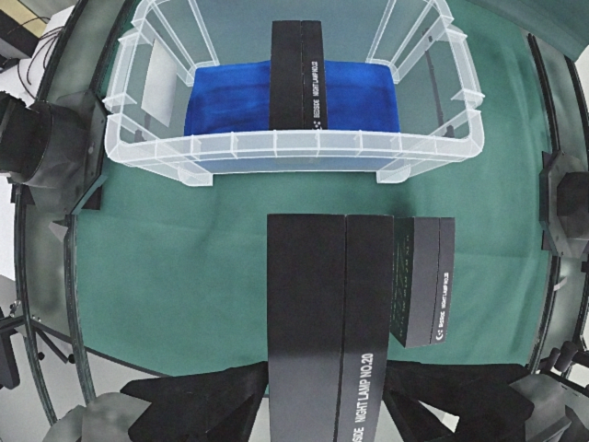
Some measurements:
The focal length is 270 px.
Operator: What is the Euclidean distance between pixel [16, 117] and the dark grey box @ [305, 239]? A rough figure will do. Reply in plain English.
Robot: Measured point to point, pixel [16, 117] and the dark grey box @ [305, 239] are 40 centimetres apart.
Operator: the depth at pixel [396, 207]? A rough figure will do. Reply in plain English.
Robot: The distance from the camera to pixel [396, 207] is 34 centimetres.
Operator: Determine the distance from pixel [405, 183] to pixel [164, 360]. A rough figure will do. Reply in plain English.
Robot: Pixel [405, 183] and pixel [164, 360] sit about 43 centimetres from each other.
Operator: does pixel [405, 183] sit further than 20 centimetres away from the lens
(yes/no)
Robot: Yes
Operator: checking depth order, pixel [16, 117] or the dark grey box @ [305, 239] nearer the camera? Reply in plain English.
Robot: Between the dark grey box @ [305, 239] and pixel [16, 117], the nearer to the camera turns out to be the dark grey box @ [305, 239].
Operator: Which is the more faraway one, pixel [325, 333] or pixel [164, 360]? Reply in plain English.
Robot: Of pixel [325, 333] and pixel [164, 360], the more distant from the viewpoint is pixel [164, 360].
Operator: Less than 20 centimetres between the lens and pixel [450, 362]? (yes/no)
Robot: No
